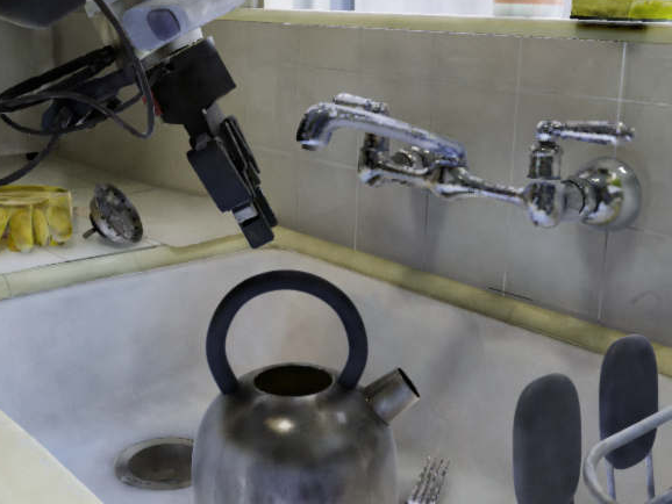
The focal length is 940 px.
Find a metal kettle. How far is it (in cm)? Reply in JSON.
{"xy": [258, 447], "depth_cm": 78.2}
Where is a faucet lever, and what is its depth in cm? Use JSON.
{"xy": [610, 137], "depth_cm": 71.3}
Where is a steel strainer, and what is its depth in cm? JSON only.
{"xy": [128, 225], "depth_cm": 113.9}
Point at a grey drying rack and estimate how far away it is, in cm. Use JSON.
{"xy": [627, 374], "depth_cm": 40.4}
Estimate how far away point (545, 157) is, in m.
0.752
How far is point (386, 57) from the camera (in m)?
1.010
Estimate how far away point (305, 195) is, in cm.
115.1
